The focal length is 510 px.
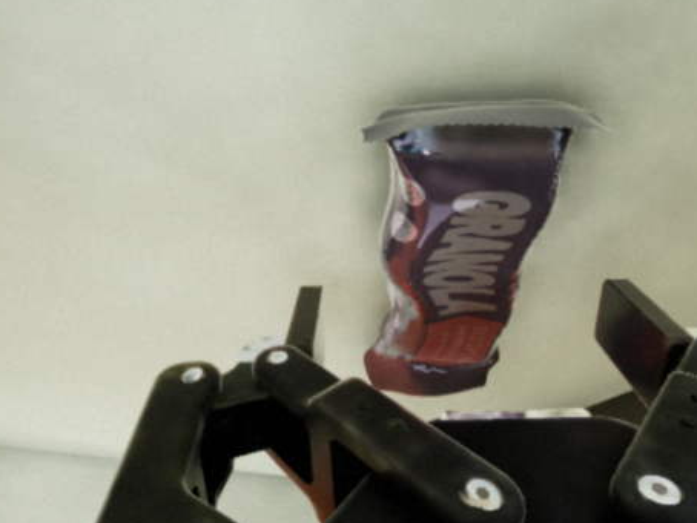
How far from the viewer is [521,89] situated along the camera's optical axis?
11.8 cm

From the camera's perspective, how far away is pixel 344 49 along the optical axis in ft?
0.36

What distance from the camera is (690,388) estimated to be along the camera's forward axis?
9.4 cm

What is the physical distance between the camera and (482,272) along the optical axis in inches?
5.86

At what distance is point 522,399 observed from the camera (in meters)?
0.28

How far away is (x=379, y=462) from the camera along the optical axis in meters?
0.08

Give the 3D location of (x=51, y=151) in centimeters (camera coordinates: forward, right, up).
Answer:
(13.3, -7.6, 2.8)

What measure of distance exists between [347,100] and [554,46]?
0.05 meters

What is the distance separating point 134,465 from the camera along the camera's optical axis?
3.42 inches

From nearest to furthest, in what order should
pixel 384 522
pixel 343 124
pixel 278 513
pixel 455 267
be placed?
1. pixel 384 522
2. pixel 343 124
3. pixel 455 267
4. pixel 278 513

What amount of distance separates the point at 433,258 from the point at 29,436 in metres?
0.32

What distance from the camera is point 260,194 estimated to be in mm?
146

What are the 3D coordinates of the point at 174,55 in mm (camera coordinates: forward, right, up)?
(111, -37, 44)

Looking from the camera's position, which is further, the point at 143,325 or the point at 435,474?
the point at 143,325

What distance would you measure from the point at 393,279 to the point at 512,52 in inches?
2.72

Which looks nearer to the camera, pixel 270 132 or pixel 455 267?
pixel 270 132

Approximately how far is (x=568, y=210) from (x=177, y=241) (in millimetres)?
120
